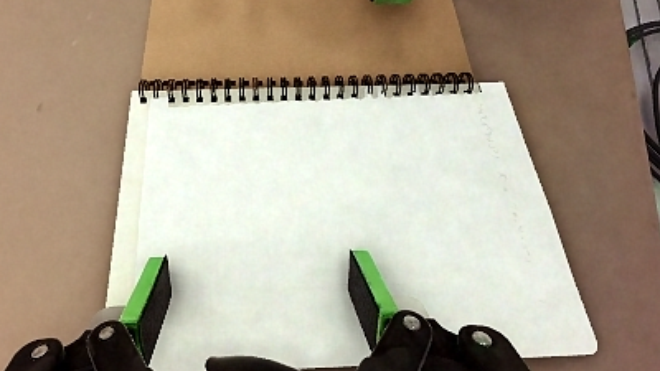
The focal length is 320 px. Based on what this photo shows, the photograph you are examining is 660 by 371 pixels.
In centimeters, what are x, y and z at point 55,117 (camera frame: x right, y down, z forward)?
(-16.8, -4.0, 15.4)

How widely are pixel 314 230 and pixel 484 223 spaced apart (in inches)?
3.38

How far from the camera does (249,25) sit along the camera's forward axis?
0.194 meters

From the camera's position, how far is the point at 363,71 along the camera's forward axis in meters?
0.203

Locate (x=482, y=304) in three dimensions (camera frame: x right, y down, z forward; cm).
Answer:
(6.4, 5.2, 17.8)

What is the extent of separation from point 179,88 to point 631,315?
26.2cm

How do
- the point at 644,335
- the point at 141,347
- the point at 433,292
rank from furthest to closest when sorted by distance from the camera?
the point at 644,335 > the point at 433,292 > the point at 141,347

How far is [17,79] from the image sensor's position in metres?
0.152

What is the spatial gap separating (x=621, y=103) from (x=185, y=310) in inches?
10.95

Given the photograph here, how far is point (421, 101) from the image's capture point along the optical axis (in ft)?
0.649

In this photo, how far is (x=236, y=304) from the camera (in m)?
0.151

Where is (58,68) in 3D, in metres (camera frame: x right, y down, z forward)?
(-0.176, -0.075, 0.160)

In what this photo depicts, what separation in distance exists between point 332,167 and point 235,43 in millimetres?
103

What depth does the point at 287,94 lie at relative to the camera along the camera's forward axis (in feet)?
0.600

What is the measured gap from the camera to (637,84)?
0.433 metres

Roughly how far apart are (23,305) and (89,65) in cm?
14.2

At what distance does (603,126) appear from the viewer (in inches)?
9.03

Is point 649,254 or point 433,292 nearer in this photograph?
point 433,292

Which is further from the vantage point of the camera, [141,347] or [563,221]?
[563,221]

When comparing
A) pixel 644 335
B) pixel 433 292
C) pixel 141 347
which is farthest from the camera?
pixel 644 335

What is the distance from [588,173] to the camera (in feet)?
0.717

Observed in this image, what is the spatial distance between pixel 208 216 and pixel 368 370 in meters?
0.098
